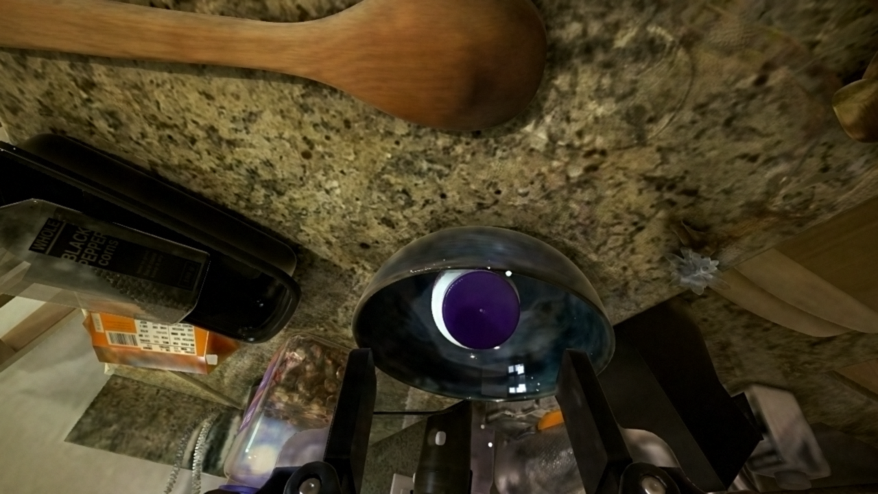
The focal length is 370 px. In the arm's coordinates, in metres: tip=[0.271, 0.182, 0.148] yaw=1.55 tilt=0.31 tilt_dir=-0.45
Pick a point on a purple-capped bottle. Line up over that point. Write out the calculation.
Purple-capped bottle: at (468, 309)
Going straight down, the gripper lands at: (485, 146)
Gap right in the picture ≈ 0.000 m
Gap up in the picture ≈ -0.035 m
Picture right, in the arm's axes = (cos(yaw), sin(yaw)) = (cos(1.55), sin(1.55)) = (0.021, 1.000)
Picture up, in the arm's axes = (-sin(yaw), cos(yaw)) = (-1.000, 0.021)
Move = gap right × picture right + gap up × picture up = 0.000 × (0.021, 1.000) + (-0.035) × (-1.000, 0.021) = (0.035, -0.001) m
Goal = tip + move = (0.271, 0.182) + (0.035, -0.001) = (0.306, 0.181) m
Length of the move = √(0.035² + (-0.001)²) = 0.035 m
Already lined up (within 0.02 m)? 0.035 ≥ 0.02, so no
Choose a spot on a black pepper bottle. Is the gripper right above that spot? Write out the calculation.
Black pepper bottle: at (68, 275)
Going straight down, the gripper lands at: (485, 146)
Gap right in the picture ≈ -0.273 m
Gap up in the picture ≈ -0.080 m
Picture right, in the arm's axes = (cos(yaw), sin(yaw)) = (cos(1.55), sin(1.55)) = (0.021, 1.000)
Picture up, in the arm's axes = (-sin(yaw), cos(yaw)) = (-1.000, 0.021)
Move = gap right × picture right + gap up × picture up = -0.273 × (0.021, 1.000) + (-0.080) × (-1.000, 0.021) = (0.074, -0.275) m
Goal = tip + move = (0.271, 0.182) + (0.074, -0.275) = (0.345, -0.093) m
Length of the move = √(0.074² + (-0.275)²) = 0.285 m
Lined up (within 0.02 m)? 0.285 ≥ 0.02, so no
